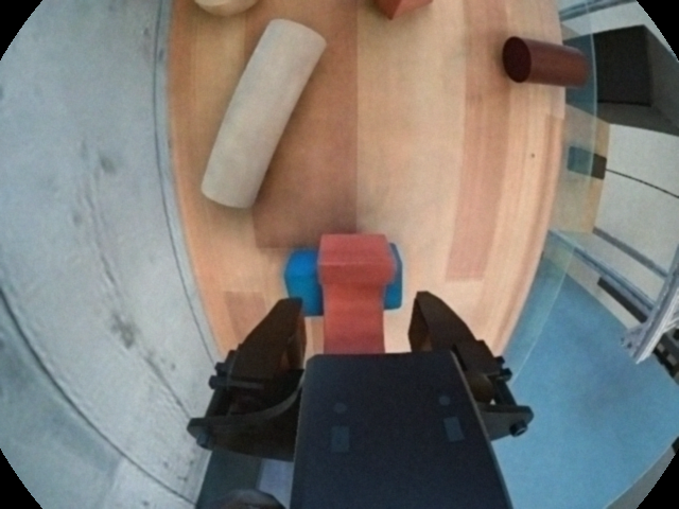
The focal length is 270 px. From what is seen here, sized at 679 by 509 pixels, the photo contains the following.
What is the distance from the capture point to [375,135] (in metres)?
0.130

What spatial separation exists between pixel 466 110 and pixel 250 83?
11.1cm

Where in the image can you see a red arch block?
(372, 267)

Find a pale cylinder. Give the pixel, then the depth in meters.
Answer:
(245,155), 0.107 meters

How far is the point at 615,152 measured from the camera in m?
0.575

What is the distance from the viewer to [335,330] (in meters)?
0.127

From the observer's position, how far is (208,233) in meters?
0.153

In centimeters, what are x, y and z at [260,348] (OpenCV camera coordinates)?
(-2.4, 2.8, 7.6)

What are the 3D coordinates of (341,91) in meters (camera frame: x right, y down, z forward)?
(0.001, -0.083, 0.120)

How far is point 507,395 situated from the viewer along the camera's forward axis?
6.5 centimetres

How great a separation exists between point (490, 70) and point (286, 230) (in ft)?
0.500

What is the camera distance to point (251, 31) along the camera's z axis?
10.3 centimetres

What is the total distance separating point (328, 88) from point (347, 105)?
1.3 centimetres

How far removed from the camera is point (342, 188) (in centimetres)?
14.2

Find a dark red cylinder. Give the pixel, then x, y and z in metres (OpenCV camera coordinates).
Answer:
(520, 56), at (0.094, -0.102, 0.090)

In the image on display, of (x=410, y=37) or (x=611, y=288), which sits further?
(x=611, y=288)

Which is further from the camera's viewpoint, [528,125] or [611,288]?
[611,288]

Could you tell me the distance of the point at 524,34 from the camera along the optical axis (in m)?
0.096

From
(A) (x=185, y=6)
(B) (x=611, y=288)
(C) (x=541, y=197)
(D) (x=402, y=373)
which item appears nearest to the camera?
(D) (x=402, y=373)

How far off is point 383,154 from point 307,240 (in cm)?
6.5
